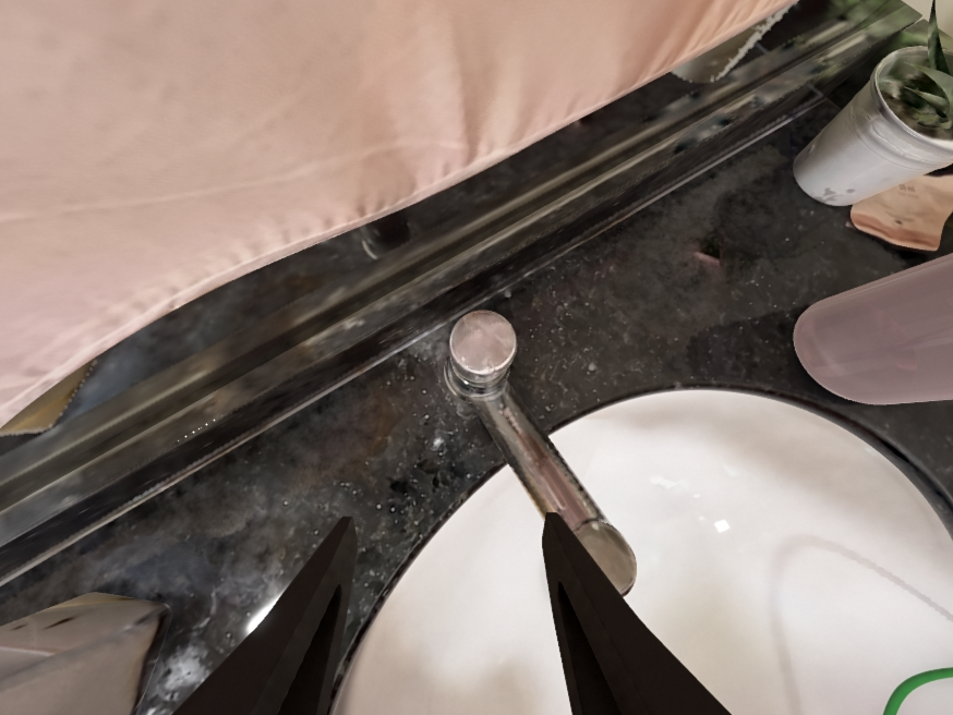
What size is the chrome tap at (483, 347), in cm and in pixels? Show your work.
True size ≈ 3.4 cm
Edges: (483, 309), (483, 382)
Apparent size = 382 - 309 = 73 px
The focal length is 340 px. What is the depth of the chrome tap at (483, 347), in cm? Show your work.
Depth = focal length · true size / apparent size = 340 · 3.4 / 73 = 15.8 cm
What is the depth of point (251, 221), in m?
0.092
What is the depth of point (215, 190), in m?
0.080
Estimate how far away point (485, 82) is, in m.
0.092
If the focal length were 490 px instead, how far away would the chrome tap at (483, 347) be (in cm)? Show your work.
Depth = focal length · true size / apparent size = 490 · 3.4 / 73 = 22.8 cm
